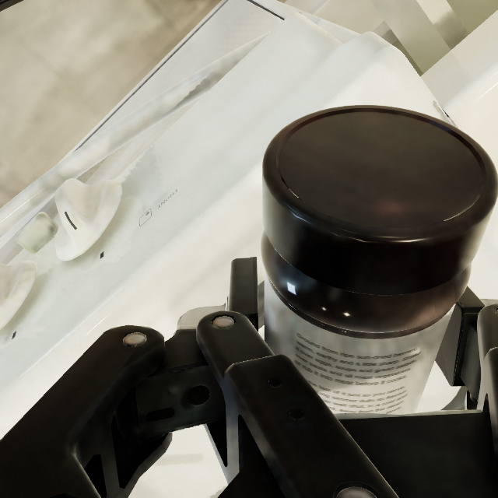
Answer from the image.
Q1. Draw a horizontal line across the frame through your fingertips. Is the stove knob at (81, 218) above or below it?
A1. In the frame, the stove knob at (81, 218) is above the fingertips.

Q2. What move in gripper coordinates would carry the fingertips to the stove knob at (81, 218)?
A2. It's 11.5 cm to the left, 2.6 cm down and 13.9 cm forward in the gripper's frame.

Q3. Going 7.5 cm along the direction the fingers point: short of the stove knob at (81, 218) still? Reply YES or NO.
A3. YES

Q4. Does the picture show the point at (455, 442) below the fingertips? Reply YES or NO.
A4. YES.

